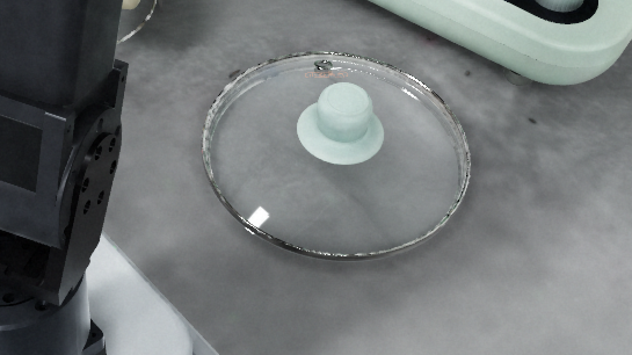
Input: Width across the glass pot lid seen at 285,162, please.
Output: approx. 16 centimetres
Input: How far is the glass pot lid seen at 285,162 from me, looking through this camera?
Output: approx. 58 centimetres
